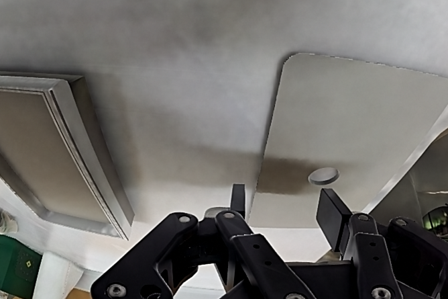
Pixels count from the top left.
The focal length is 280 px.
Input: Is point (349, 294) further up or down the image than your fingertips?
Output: Down.
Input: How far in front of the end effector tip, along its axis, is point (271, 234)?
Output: 7.9 centimetres.
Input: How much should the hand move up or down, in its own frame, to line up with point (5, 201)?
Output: 6.9 centimetres down.
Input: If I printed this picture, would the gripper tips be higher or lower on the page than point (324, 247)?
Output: Higher.
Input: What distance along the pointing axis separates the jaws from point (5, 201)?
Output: 9.4 centimetres.
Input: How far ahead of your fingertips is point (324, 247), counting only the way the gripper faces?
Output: 10.3 centimetres.
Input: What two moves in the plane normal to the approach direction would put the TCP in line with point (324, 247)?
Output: 7.2 centimetres to the right; 11.0 centimetres down.
